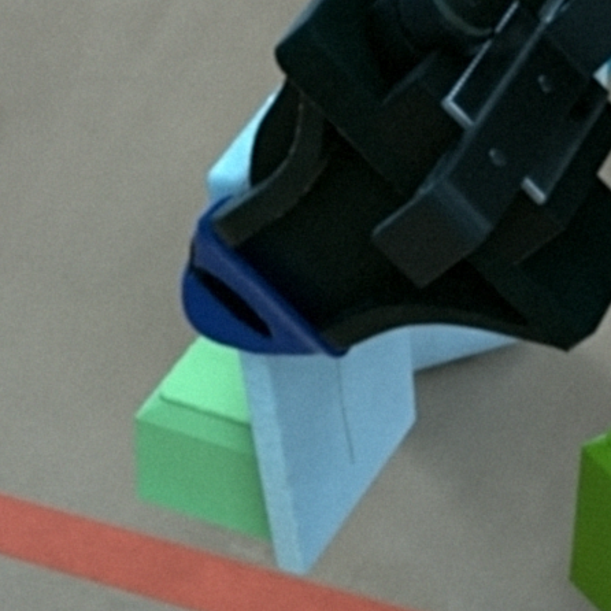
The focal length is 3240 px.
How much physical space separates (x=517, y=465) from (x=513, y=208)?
34.8 cm

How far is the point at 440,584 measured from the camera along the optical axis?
0.761 metres

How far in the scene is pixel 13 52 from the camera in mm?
945

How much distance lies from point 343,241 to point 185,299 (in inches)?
1.67

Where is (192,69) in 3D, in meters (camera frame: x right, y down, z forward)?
(-0.033, -0.068, 0.940)

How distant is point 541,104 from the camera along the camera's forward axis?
0.454 metres

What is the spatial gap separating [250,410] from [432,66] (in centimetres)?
11.5

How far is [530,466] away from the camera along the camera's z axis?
797 millimetres

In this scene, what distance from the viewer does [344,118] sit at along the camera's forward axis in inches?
18.01

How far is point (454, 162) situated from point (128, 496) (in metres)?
0.360

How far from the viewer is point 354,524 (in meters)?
0.778

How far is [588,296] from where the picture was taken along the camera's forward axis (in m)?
0.467

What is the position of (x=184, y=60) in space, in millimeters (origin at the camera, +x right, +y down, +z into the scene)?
(-35, -71, 943)

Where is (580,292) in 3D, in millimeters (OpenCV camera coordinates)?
(40, -2, 466)

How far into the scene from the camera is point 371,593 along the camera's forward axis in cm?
75.8

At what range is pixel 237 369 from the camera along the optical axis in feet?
1.918
